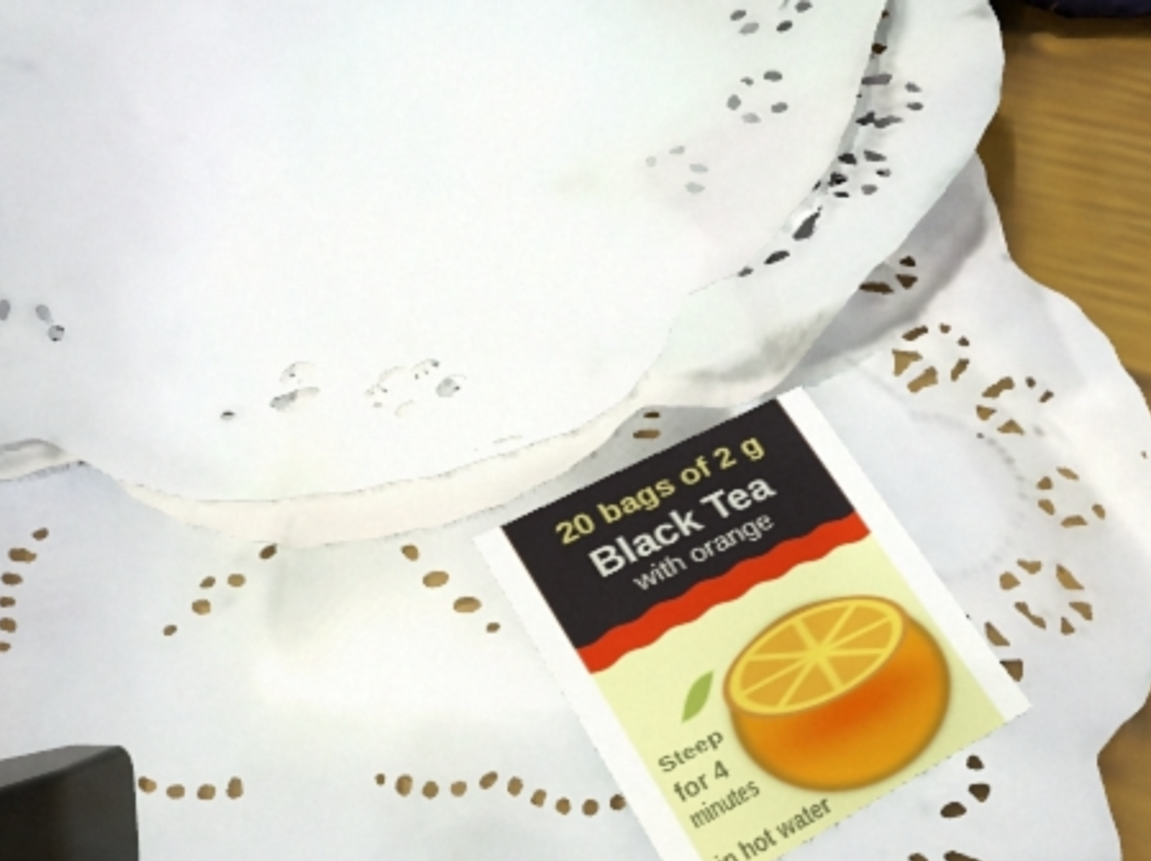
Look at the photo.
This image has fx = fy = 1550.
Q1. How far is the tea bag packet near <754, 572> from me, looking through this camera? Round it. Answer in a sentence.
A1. From the lens, the tea bag packet near <754, 572> is about 22 cm away.

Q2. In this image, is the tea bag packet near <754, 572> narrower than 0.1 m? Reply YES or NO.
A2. YES

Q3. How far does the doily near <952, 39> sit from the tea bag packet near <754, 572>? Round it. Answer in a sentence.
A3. The distance of the tea bag packet near <754, 572> from the doily near <952, 39> is about 10 cm.

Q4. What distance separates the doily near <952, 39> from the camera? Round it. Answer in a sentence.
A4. The camera is separated from the doily near <952, 39> by 25 cm.

